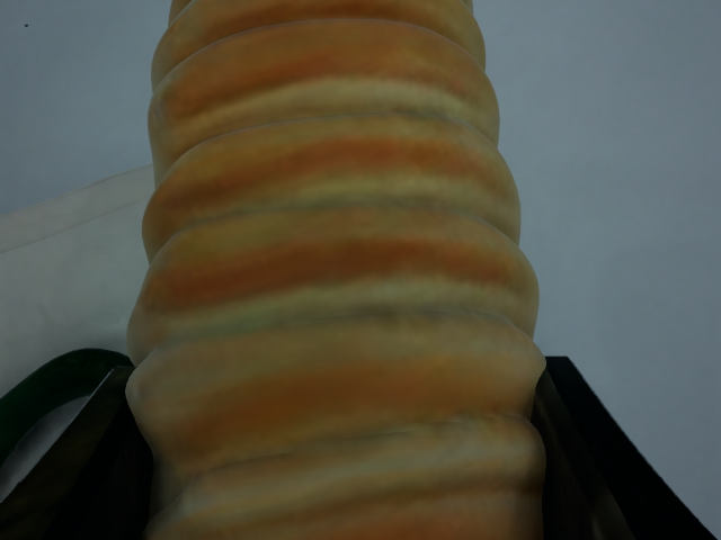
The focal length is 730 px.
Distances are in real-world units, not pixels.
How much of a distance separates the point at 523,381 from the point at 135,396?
0.166ft

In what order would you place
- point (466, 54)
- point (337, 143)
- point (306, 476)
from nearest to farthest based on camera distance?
point (306, 476) → point (337, 143) → point (466, 54)

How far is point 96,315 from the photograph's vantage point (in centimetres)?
26.1

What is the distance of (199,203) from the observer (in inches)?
4.26

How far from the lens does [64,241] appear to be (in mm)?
264

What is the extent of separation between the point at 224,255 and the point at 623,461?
0.056 m

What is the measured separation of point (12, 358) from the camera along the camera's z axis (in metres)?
0.263

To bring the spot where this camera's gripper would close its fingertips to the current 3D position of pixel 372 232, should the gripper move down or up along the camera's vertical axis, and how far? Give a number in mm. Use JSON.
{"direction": "up", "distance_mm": 26}

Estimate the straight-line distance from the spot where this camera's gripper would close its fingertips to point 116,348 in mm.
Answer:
169

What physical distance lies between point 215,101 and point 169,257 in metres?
0.028

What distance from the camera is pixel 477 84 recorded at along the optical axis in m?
0.125

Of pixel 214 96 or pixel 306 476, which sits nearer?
pixel 306 476

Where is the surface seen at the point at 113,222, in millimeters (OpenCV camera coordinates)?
(-89, -17, 262)

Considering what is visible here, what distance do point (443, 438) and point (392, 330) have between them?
0.015 m

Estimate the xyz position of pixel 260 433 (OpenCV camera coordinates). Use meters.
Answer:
(-0.012, 0.020, 0.088)

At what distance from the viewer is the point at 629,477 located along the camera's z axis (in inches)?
3.26

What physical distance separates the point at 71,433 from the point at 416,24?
88 millimetres

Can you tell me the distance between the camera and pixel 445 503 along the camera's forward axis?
8.8 centimetres

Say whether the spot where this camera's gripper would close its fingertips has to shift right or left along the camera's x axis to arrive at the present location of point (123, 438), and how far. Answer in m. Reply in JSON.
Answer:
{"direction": "left", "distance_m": 0.027}

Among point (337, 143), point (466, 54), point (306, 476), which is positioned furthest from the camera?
point (466, 54)

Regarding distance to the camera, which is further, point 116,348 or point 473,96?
point 116,348

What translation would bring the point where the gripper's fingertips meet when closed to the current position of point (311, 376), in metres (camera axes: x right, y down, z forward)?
(-0.003, -0.008, -0.022)

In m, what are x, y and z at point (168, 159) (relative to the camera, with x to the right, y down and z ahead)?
(-0.032, -0.019, 0.122)

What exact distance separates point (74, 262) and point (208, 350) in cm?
19.0

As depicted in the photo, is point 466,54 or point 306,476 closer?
point 306,476

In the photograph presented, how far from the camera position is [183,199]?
11.0 cm

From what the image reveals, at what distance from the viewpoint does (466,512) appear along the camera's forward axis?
88 mm
